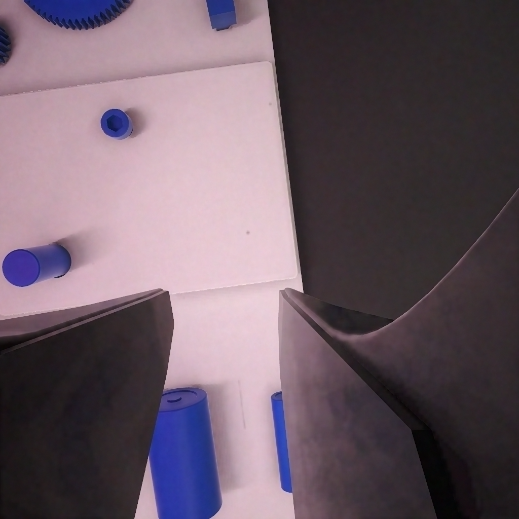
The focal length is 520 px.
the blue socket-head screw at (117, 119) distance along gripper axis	5.6 in
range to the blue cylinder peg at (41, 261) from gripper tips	5.4 in
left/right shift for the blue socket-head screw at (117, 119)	2.3 in left
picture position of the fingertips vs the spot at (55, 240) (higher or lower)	lower
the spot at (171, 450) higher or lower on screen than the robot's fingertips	lower
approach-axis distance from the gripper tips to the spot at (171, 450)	1.5 in
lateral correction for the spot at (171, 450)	left
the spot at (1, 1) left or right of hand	left
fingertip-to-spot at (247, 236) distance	5.6 in
